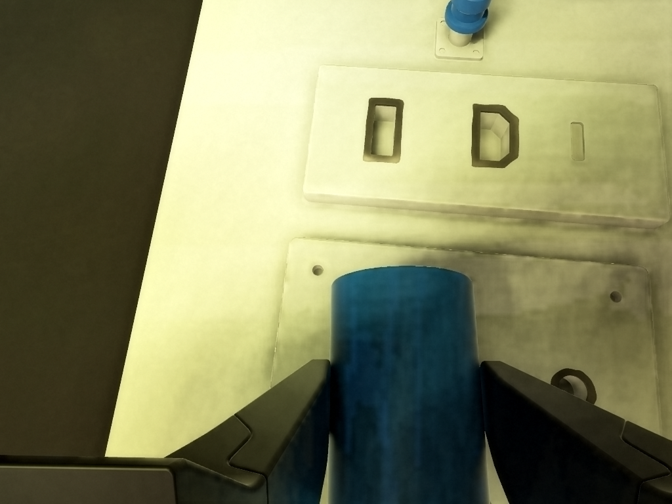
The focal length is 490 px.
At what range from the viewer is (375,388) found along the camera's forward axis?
9.4cm

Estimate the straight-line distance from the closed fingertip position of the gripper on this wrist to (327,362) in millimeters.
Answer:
17

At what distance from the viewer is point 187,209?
0.559ft

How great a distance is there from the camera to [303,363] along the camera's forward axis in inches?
5.73

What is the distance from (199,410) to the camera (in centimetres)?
15.1

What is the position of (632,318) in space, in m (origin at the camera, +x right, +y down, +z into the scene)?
(0.088, 0.020, 0.146)

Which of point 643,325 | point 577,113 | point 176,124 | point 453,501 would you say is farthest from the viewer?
point 176,124

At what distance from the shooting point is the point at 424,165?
0.162 m

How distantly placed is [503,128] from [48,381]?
0.175 m

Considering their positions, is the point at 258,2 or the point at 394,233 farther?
the point at 258,2

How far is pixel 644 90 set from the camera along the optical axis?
0.167 meters

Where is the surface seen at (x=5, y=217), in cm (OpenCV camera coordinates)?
(-12.0, -1.3, 17.9)

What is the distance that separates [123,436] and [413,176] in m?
0.122

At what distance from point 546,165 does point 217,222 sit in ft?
0.365

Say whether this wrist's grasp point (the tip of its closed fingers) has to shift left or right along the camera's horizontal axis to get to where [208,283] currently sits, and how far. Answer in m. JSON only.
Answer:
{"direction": "left", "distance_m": 0.055}

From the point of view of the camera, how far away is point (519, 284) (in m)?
0.150

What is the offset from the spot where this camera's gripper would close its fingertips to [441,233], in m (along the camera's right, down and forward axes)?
(0.022, -0.035, 0.056)

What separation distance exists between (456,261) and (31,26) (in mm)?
195

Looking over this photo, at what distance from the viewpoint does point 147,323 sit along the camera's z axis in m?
0.160

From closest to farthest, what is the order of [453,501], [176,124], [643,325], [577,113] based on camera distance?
[453,501] → [643,325] → [577,113] → [176,124]

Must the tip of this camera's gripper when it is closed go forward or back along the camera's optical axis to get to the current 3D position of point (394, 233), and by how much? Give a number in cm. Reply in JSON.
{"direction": "forward", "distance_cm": 5.7}

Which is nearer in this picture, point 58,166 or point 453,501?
point 453,501

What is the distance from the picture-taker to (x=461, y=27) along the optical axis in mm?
170

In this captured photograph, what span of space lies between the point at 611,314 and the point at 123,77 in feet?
0.634

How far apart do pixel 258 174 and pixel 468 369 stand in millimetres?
105

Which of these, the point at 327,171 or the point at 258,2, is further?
the point at 258,2

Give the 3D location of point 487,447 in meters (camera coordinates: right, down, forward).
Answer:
(0.042, 0.054, 0.137)
